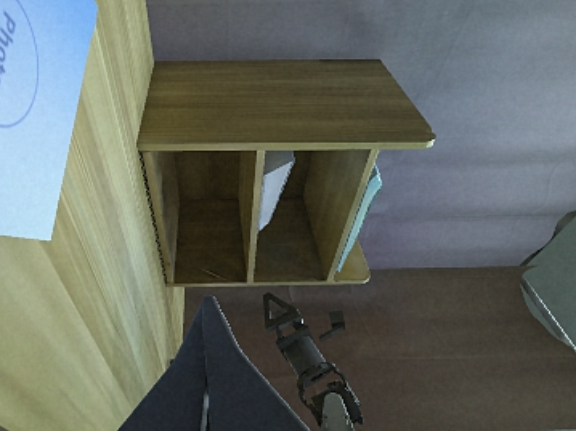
farthest of pixel (117, 136) and pixel (21, 335) = pixel (117, 136)
est. distance pixel (296, 165) to pixel (117, 136) (m) = 0.516
pixel (296, 165)-pixel (114, 351) closer to camera = pixel (114, 351)
distance pixel (271, 114) to pixel (207, 159) (m) = 0.288
